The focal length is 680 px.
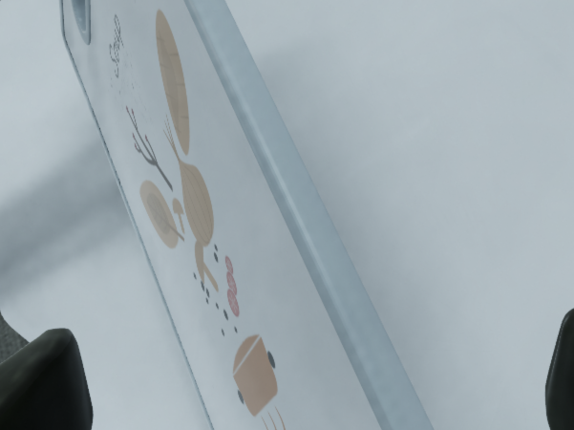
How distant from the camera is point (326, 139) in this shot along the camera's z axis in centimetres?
45.4

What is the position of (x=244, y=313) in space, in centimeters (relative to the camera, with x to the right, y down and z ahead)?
(-1.7, 3.9, 26.9)

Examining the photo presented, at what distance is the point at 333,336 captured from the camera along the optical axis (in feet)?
0.65

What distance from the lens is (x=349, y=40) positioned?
48.0 cm

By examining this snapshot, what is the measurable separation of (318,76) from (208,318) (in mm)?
220

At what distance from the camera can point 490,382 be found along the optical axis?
356 mm

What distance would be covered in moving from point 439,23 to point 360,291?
31.7cm

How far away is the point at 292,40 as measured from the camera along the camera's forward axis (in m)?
0.50

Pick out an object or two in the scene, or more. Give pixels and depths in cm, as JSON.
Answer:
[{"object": "white cutting board", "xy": [205, 199], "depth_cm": 27.7}]

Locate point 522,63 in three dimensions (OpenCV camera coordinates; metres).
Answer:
(0.148, -0.095, 0.424)

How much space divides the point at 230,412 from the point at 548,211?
0.21 m

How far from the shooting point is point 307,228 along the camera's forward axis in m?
0.20

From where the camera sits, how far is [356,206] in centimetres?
42.6

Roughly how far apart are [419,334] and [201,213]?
159mm

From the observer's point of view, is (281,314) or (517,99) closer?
(281,314)

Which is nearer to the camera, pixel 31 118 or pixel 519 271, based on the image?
pixel 519 271

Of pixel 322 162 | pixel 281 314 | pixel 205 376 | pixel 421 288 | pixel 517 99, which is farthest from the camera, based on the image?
pixel 322 162

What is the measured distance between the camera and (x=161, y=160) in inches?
12.77
